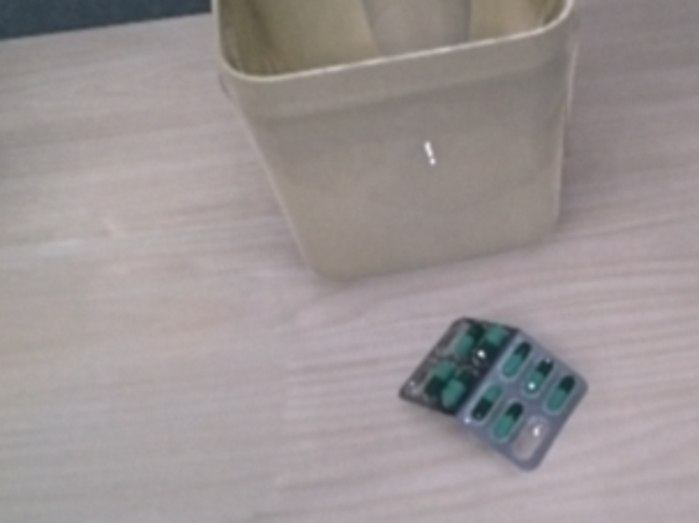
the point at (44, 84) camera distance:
26.0 in.
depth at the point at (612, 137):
21.5 in.
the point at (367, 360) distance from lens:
19.1 in.
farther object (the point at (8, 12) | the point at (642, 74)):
The point at (8, 12).
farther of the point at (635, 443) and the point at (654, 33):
The point at (654, 33).
